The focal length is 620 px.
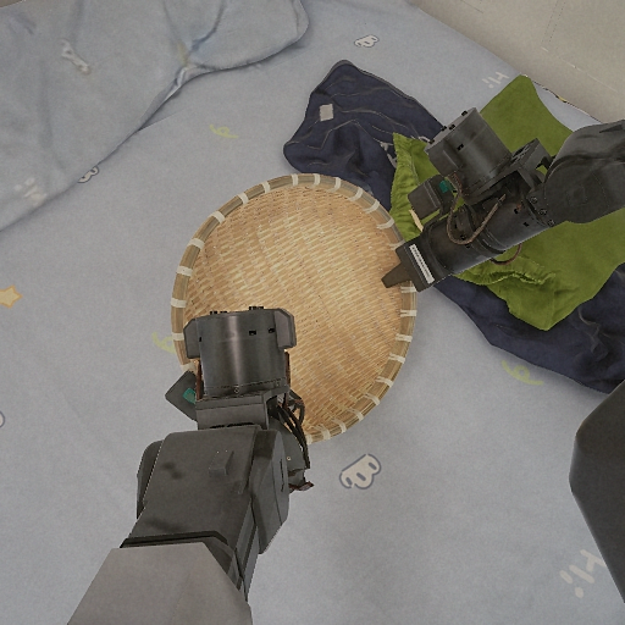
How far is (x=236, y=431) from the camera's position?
34.5 centimetres

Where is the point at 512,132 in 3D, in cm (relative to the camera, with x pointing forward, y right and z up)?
(106.6, 34.2, 30.9)

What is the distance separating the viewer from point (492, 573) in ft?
2.181

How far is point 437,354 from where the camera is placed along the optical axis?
0.816m

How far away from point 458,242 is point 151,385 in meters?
0.422

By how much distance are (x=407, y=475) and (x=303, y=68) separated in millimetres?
782

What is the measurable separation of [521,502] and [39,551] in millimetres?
532

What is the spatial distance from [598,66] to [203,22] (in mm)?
734

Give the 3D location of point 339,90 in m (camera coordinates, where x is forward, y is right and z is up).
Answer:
(1.078, 0.048, 0.384)

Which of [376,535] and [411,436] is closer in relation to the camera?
[376,535]

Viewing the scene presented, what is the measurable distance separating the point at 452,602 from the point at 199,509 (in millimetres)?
458

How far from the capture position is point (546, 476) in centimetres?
72.7

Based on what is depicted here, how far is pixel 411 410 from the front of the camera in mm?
769

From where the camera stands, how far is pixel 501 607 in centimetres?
64.6

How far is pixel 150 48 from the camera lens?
1141 millimetres

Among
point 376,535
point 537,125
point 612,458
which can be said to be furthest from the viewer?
point 537,125

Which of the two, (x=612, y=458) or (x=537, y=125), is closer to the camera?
(x=612, y=458)

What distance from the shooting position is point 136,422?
0.745 metres

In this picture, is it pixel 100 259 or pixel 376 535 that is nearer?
pixel 376 535

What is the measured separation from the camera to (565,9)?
1075mm

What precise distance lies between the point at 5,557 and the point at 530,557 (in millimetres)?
560

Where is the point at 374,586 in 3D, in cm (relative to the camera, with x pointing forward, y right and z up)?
(65.2, 6.5, -28.7)

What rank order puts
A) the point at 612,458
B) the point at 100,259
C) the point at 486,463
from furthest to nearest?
the point at 100,259, the point at 486,463, the point at 612,458
